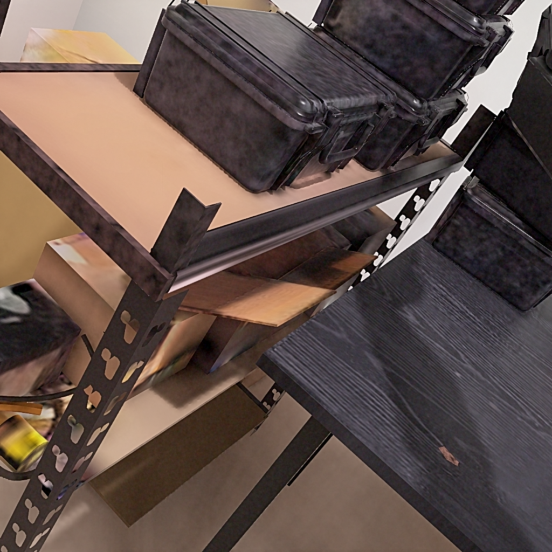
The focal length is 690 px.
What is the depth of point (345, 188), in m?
0.89
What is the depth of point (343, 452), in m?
1.82
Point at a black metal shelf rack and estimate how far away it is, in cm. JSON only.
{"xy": [153, 312], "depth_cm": 59.0}
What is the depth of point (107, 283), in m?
0.89
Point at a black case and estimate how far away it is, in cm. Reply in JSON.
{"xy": [190, 73], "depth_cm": 74.6}
